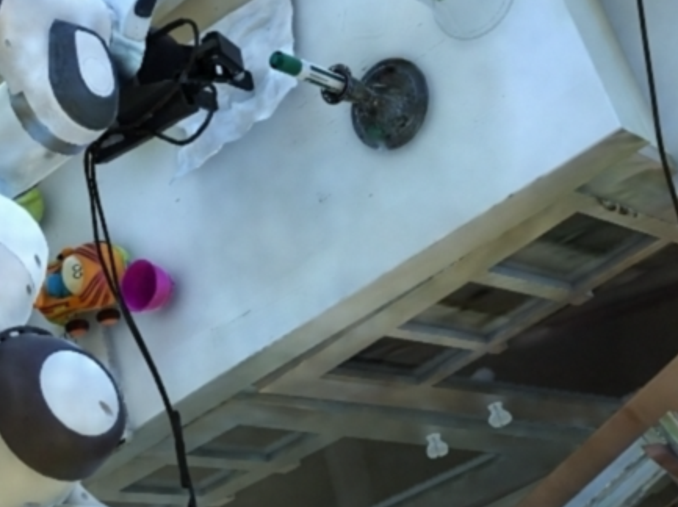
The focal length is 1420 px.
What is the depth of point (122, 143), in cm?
142.3
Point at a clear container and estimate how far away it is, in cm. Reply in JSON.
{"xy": [468, 0], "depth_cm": 133.5}
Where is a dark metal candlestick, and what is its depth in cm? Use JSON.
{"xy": [375, 118], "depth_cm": 141.8}
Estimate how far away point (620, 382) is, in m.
2.06
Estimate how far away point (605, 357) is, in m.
1.94
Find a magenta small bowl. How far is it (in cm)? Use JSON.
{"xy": [143, 282], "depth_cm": 162.7}
